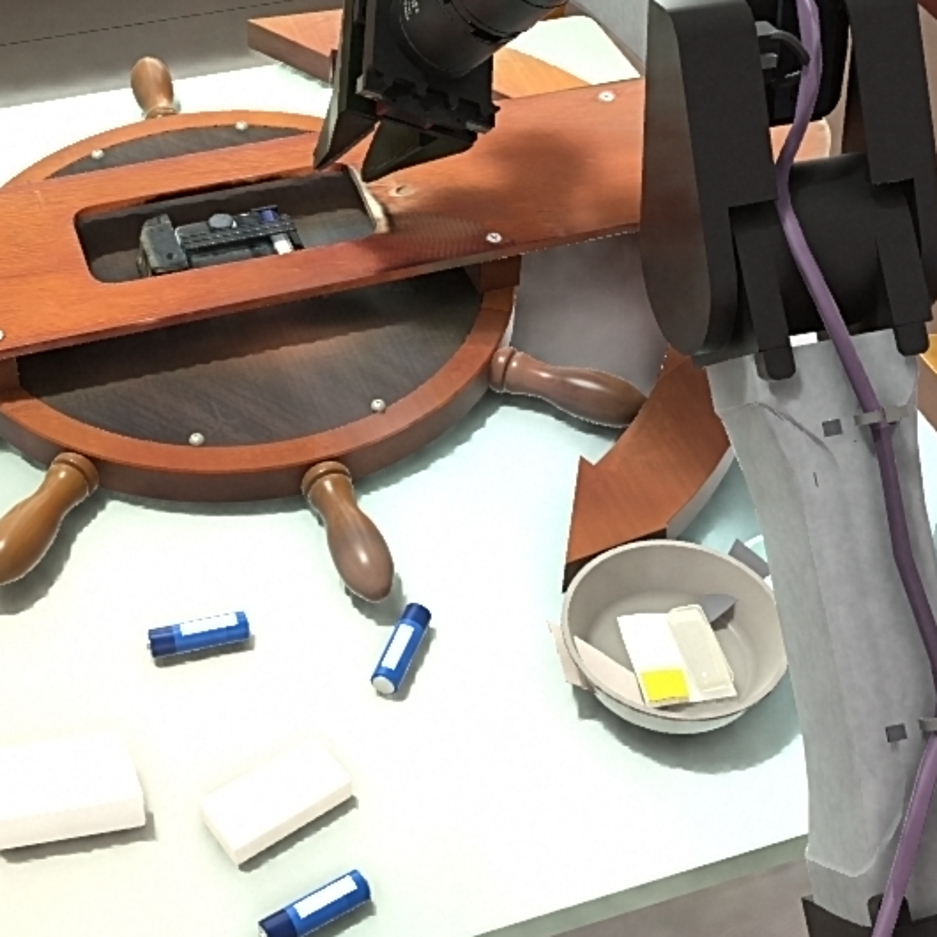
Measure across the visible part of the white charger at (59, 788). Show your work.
Actual size ≈ 4.3 cm
Opposite edges: (51, 740), (67, 837)
Size in pixels = √((67 − 51)² + (837 − 740)²) = 98 px
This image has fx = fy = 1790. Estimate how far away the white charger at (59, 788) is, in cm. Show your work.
Distance from the camera = focal length × actual size ÷ size in pixels = 1790 × 4.3 ÷ 98 = 78.5 cm
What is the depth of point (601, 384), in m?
0.99
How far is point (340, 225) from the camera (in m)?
1.10
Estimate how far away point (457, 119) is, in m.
0.95
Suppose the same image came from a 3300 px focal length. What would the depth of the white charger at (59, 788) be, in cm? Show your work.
Distance from the camera = focal length × actual size ÷ size in pixels = 3300 × 4.3 ÷ 98 = 144.8 cm
